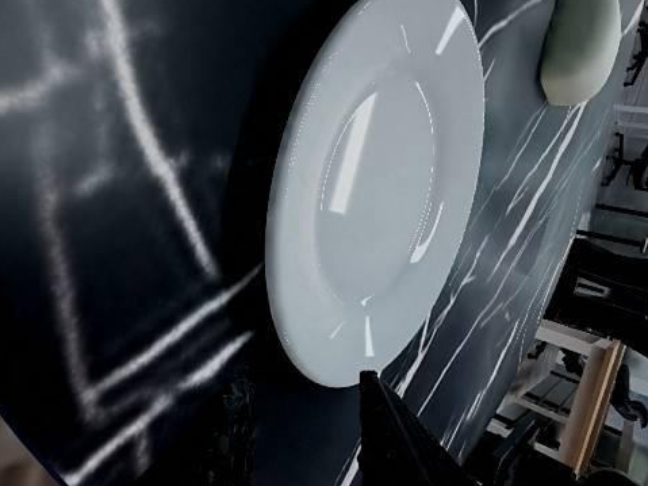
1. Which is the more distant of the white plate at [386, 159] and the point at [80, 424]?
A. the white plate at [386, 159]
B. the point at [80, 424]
A. the white plate at [386, 159]
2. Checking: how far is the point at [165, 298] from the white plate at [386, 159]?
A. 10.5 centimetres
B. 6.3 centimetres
A. 10.5 centimetres
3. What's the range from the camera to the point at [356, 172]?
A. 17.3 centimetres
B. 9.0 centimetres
A. 17.3 centimetres
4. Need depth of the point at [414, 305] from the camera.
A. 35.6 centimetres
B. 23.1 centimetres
B. 23.1 centimetres
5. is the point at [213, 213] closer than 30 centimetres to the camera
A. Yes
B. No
A. Yes
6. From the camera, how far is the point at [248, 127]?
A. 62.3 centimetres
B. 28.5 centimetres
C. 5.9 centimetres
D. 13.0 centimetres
D. 13.0 centimetres
